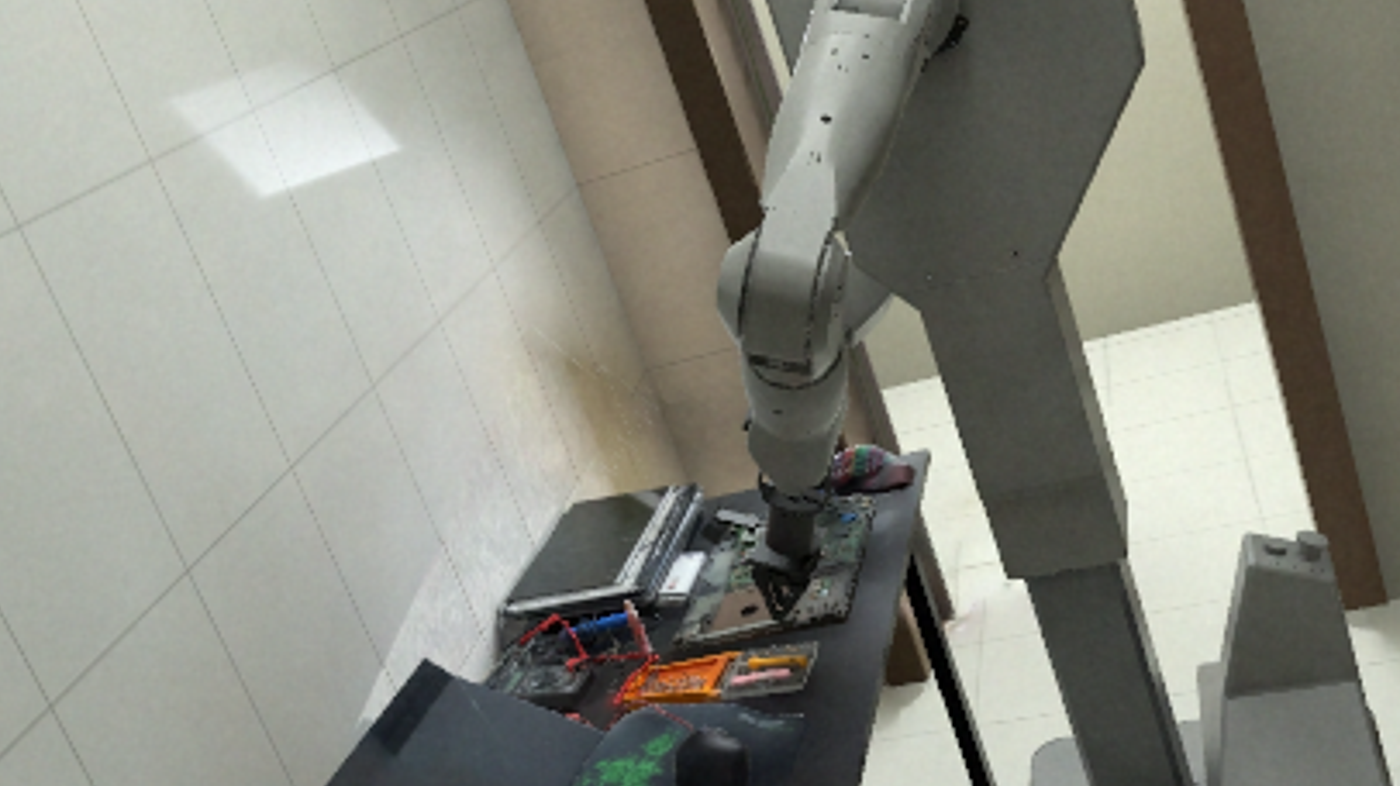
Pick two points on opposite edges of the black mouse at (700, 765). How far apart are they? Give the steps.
Real size ≈ 8.6 cm
Opposite edges: (673, 765), (748, 765)
Apparent size = 748 − 673 = 75 px
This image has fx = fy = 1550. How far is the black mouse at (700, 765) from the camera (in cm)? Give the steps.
Distance from the camera = focal length × real size ÷ apparent size = 1550 × 8.6 ÷ 75 = 177.7 cm
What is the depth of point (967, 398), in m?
1.91
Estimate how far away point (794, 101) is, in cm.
143.6
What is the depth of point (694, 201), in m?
2.95
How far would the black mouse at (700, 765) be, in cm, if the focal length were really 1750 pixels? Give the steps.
Distance from the camera = focal length × real size ÷ apparent size = 1750 × 8.6 ÷ 75 = 200.7 cm
